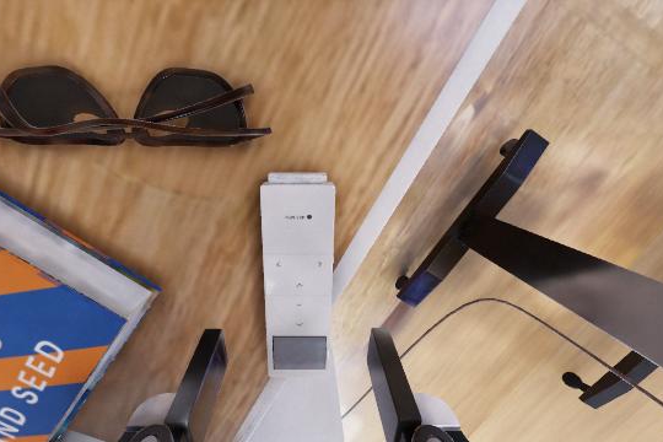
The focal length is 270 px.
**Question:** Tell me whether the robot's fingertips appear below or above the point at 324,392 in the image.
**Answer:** In the image, the robot's fingertips are above the point at 324,392.

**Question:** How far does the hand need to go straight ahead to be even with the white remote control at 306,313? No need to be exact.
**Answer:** 4 centimetres.

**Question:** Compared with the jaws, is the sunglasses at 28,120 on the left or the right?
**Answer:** left

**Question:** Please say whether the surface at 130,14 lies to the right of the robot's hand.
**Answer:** no

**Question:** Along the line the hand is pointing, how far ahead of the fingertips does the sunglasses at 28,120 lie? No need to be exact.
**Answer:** Still 6 centimetres.

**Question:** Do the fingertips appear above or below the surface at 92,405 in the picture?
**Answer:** In the picture, the fingertips are above the surface at 92,405.

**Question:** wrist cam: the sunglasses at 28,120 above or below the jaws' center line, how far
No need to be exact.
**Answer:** That's 9 centimetres up, gripper frame.

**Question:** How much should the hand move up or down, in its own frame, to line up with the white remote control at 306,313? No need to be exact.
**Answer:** In gripper coordinates, the vertical correction needed to align with the white remote control at 306,313 is 2 centimetres down.

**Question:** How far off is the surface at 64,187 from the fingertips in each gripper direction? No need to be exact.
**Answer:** The fingertips need to go 14 centimetres to the left, 5 centimetres up and 6 centimetres forward.

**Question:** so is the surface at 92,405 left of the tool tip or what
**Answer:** yes

